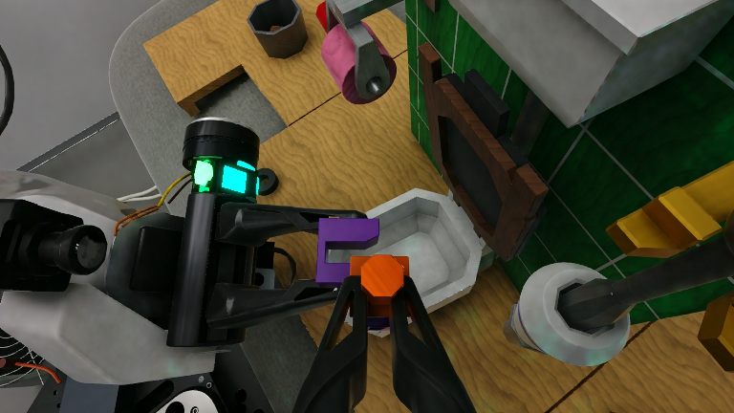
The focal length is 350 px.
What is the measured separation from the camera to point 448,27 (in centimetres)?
16.9

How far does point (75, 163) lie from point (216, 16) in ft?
2.319

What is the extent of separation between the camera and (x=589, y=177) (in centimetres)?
12.5

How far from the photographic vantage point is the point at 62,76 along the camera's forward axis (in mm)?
683

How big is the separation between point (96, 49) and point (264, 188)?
649 millimetres

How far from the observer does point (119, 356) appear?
147 millimetres

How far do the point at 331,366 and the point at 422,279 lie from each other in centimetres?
18.4

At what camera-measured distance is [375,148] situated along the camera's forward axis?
31.2cm

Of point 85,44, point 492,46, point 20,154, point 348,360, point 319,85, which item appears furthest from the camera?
point 20,154

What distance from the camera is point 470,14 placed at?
0.098m

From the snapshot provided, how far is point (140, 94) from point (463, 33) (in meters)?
0.451

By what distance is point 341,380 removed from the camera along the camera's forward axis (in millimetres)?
64

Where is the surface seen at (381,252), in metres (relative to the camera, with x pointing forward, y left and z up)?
(0.254, -0.011, -0.034)

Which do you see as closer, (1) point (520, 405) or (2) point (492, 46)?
(2) point (492, 46)

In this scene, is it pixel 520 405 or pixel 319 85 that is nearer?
pixel 520 405

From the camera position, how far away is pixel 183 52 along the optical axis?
15.93 inches

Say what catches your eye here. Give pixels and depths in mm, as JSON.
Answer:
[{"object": "bin", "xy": [292, 14], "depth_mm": 378}, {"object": "rod", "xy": [712, 266], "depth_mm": 38}]

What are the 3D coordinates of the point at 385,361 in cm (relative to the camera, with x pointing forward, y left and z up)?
(24.0, -1.3, -10.6)
